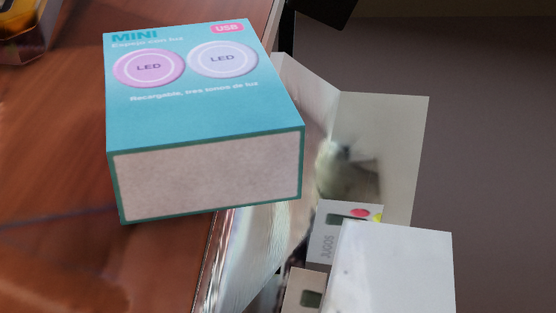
Do you think the spot at pixel (284, 8) or the teal box located at (201, 83) is closer to the camera? Answer: The teal box located at (201, 83).
How long would a straight line from the spot at pixel (205, 113) to the teal box located at (201, 83) be? Use mm. Answer: 30 millimeters.
What's the camera's distance to the spot at pixel (139, 207)? Use mm. Answer: 272 millimeters.
For this image, determine the depth of the spot at pixel (296, 114). Use mm. Answer: 279 millimeters.
Compare the spot at pixel (324, 255) with the spot at pixel (205, 113): which one is closer to the camera? Answer: The spot at pixel (205, 113).
distance camera the spot at pixel (125, 188)
Use mm. Answer: 264 millimeters.
What depth does the camera see the spot at pixel (168, 166) at? Use mm. Answer: 263 millimeters.
